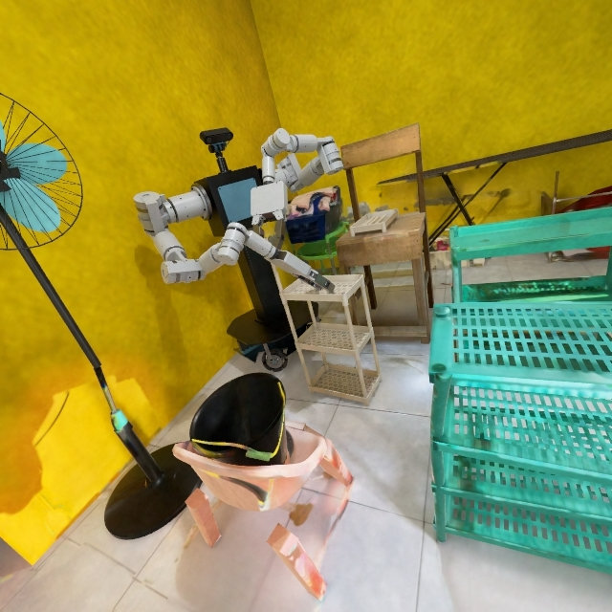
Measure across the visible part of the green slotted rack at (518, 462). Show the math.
True size ≈ 59.6 cm
Edges: (520, 302), (520, 551)
Size in pixels = 551 - 302 = 249 px
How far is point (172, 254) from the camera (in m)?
1.252
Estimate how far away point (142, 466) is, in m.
1.188
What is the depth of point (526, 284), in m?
1.321
